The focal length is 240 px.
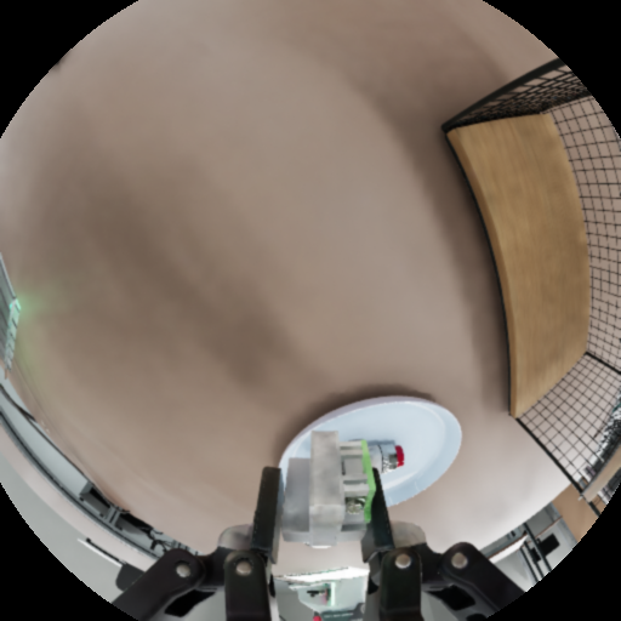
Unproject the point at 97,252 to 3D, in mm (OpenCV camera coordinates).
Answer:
(-181, -49, 149)

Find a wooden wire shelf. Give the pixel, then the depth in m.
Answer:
[540,256], 0.137 m

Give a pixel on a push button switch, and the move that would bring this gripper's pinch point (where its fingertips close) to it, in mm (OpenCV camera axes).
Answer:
(315, 497), offset (-4, -19, -30)

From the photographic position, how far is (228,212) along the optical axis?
147 millimetres

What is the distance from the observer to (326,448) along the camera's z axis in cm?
7.6

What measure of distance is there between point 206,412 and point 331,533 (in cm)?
17.1

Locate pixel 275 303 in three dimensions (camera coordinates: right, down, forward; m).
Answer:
(-0.024, -0.005, 0.166)

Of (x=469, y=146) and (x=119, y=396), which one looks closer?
(x=469, y=146)

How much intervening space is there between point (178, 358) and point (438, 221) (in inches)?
8.87

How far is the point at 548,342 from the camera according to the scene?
0.527 feet

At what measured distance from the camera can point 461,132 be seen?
0.112 m

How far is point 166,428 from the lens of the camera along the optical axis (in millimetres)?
202

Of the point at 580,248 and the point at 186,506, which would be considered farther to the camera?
the point at 186,506

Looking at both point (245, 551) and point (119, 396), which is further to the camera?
point (119, 396)

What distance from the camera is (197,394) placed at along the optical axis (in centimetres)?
18.8

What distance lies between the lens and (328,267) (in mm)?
159

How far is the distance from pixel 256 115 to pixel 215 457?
0.308 metres

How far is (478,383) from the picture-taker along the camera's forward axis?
193 millimetres
